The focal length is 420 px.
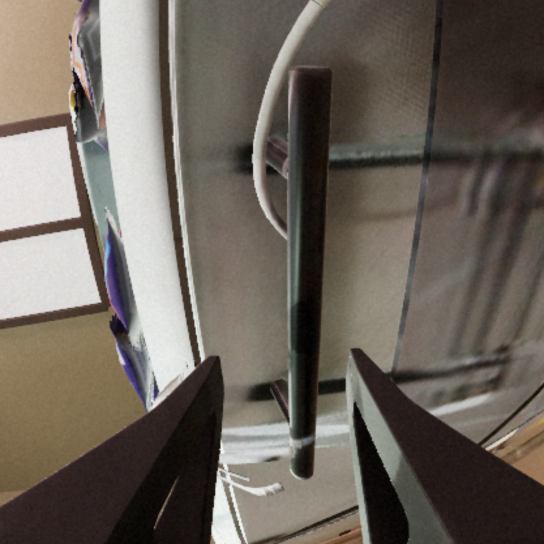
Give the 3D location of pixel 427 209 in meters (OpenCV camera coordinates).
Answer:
(0.058, -0.023, 0.147)

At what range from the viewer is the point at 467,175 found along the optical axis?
0.146 metres

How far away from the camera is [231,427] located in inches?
6.63

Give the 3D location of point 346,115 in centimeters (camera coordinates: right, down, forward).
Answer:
(2.2, -4.7, 11.9)

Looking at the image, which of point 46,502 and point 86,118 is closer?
point 46,502

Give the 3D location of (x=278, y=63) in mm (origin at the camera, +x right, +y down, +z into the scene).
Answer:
(1, -41, 76)

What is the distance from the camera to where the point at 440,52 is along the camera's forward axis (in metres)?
0.117

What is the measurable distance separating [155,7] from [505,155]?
14.1 centimetres

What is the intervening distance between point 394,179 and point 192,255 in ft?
0.234

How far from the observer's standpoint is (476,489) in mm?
48

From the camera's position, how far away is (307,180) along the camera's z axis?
0.092m

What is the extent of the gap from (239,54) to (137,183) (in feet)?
0.153

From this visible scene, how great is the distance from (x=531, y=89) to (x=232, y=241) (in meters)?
0.134

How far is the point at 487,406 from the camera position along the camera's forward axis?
25.2 centimetres

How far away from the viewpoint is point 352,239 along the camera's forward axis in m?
0.142

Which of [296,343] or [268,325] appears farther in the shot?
[268,325]

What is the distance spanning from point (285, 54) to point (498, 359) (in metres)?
0.224

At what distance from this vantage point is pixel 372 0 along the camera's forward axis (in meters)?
0.102

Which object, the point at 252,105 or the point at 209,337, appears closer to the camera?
the point at 252,105

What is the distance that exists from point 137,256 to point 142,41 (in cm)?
6.4

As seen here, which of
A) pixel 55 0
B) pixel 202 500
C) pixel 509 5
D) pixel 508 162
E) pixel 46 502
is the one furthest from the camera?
pixel 55 0

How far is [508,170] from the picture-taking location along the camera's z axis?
15.3 cm

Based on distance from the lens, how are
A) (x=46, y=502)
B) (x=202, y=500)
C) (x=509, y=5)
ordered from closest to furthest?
(x=46, y=502)
(x=202, y=500)
(x=509, y=5)
